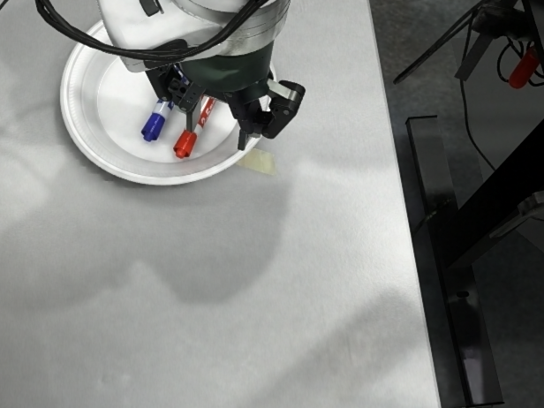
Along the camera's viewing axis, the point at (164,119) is 69.7 centimetres out.
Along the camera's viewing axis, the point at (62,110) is 68.0 centimetres out.
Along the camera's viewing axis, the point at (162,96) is 59.6 centimetres out.
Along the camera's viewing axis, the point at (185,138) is 68.4 centimetres out.
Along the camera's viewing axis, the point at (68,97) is 68.7 centimetres out.
